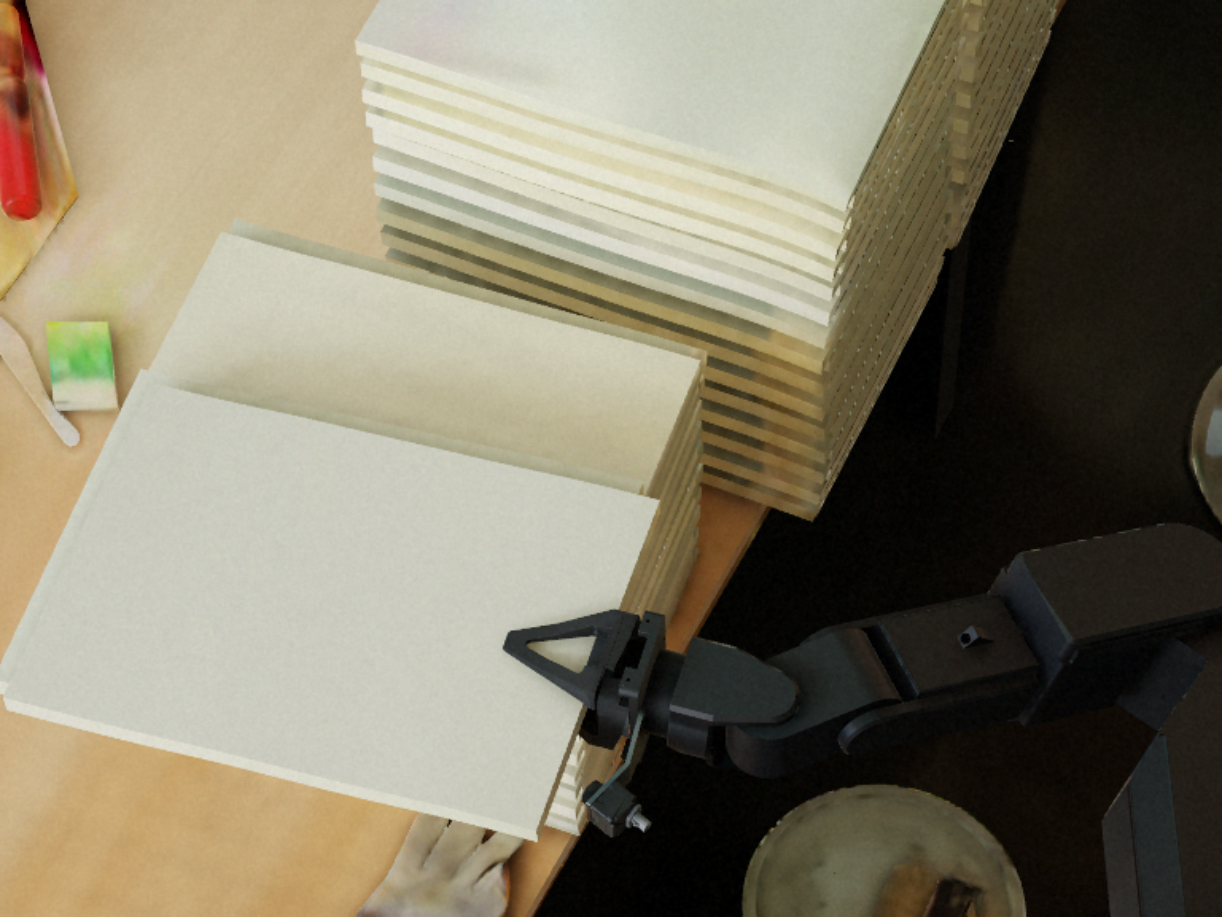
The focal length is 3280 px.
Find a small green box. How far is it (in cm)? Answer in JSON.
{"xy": [83, 384], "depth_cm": 273.9}
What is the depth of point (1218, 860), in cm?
211.5
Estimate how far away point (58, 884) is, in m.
2.51
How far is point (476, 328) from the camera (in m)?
2.40
